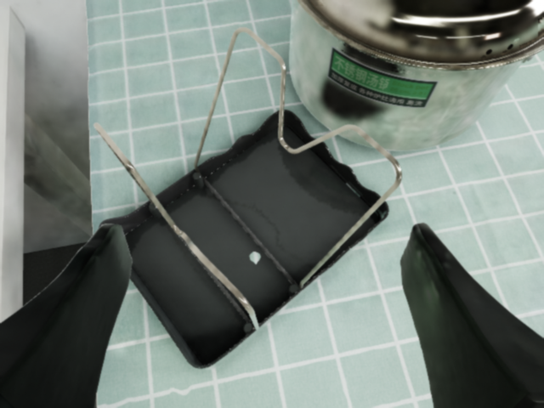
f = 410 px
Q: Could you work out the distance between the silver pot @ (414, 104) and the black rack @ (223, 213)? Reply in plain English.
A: About 180 millimeters.
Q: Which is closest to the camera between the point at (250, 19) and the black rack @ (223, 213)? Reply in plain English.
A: The black rack @ (223, 213) is nearer the lens.
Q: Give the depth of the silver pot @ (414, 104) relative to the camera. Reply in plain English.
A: Maybe 314 millimeters.
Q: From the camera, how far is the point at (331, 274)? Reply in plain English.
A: Roughly 340 millimeters from the viewpoint.
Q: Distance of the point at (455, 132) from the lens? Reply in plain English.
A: Roughly 365 millimeters.
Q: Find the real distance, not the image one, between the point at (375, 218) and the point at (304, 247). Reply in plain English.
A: Roughly 67 millimeters in a straight line.
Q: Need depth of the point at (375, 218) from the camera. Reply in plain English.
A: Maybe 357 millimeters.
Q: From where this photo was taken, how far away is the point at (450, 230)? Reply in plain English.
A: Looks like 354 millimeters.
